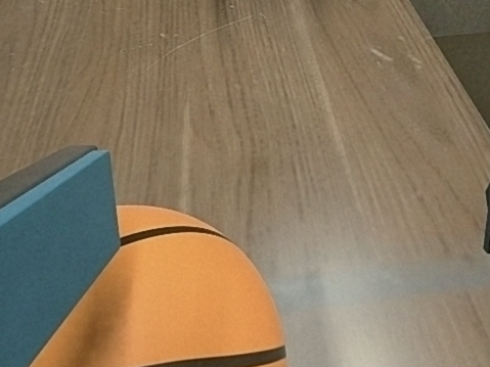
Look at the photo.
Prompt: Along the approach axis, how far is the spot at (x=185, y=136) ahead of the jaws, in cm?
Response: Roughly 21.6 centimetres

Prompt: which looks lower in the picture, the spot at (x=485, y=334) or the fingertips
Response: The spot at (x=485, y=334)

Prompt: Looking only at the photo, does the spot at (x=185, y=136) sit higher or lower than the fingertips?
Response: Higher

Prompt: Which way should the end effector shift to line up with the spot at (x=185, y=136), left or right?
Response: Left

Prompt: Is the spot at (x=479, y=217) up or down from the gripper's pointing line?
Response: Down

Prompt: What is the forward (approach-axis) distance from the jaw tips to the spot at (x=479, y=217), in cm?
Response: Roughly 16.3 centimetres

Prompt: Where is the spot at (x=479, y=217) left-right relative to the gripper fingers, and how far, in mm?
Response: Right: 116 millimetres

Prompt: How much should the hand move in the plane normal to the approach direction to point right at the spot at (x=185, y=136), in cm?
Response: Left: 7.8 centimetres and down: 4.4 centimetres

